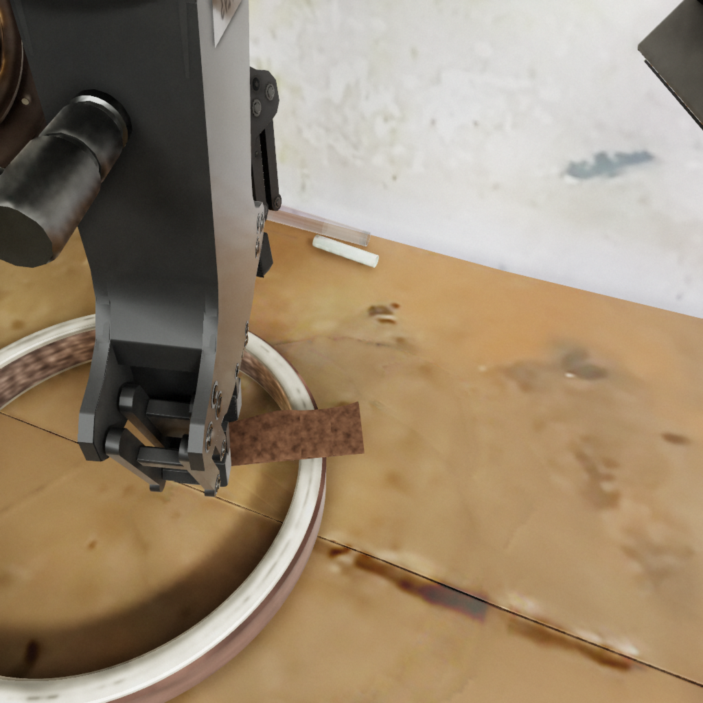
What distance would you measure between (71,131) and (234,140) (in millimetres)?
41

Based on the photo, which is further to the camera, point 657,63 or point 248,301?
point 248,301

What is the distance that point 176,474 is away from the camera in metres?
0.151

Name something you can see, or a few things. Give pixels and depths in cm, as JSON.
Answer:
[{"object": "clear plastic tube", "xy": [313, 222], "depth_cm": 32.7}, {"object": "large round ring", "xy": [153, 675], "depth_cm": 15.5}, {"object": "brown sandpaper strip", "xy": [312, 429], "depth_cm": 19.3}]

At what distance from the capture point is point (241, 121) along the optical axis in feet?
0.374

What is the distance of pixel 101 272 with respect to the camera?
0.350 ft

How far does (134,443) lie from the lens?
0.124 m

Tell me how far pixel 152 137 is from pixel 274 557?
13.9 centimetres

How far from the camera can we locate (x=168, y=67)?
78 millimetres

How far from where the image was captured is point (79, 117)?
0.074 m

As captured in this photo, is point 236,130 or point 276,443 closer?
point 236,130

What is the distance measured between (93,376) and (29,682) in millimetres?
105

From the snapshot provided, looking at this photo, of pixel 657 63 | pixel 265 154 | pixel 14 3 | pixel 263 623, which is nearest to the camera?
pixel 14 3

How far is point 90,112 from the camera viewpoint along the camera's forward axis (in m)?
0.076

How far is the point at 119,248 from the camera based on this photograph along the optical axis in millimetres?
102

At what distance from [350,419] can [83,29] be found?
0.144 metres

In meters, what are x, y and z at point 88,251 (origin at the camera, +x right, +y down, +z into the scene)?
(-0.050, -0.019, 0.103)

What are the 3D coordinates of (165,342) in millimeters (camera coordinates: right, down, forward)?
(-39, -2, 113)
